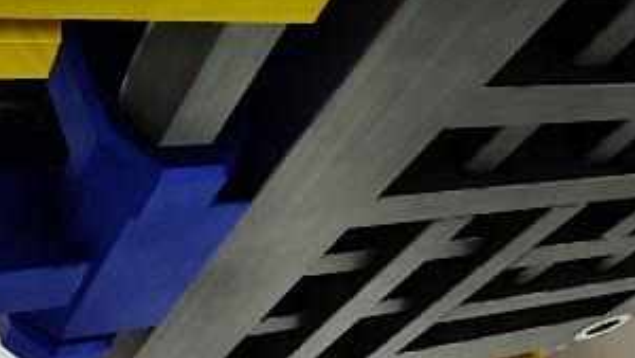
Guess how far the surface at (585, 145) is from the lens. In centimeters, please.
roughly 15.0 cm

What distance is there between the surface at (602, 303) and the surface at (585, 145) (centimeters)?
roughly 10.2 cm

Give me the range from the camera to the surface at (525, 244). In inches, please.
roughly 6.6 in

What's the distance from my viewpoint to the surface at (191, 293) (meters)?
roughly 0.134 m

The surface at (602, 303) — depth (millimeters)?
roughly 241 mm

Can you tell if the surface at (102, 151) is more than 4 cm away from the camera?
yes

